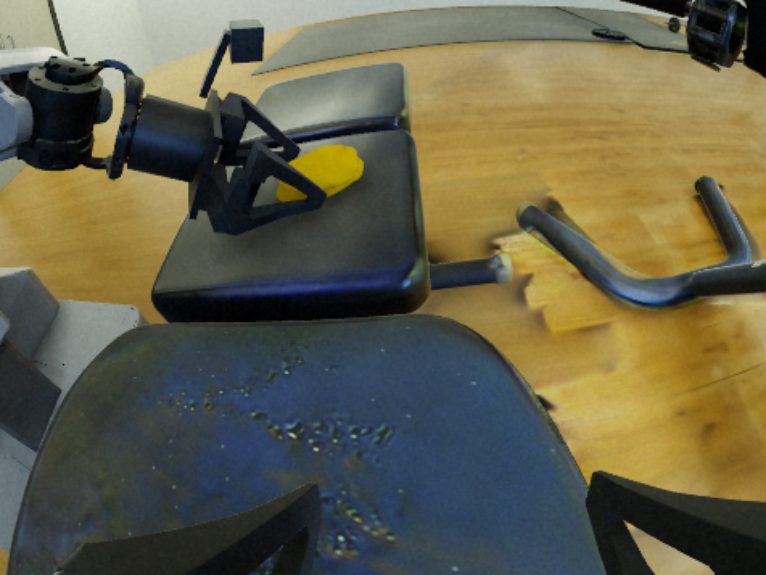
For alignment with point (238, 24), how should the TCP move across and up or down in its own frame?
13.8 cm to the left, 21.9 cm up
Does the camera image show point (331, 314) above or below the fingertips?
above
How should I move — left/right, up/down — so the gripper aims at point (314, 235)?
9.8 cm to the left, 7.5 cm up
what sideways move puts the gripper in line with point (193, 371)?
16.2 cm to the left
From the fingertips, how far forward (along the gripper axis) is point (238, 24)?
12.0 cm
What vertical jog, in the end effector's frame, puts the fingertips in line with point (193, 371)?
1.1 cm down
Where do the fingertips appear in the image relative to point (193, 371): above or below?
below
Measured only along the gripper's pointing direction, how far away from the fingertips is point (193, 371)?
11.1 cm
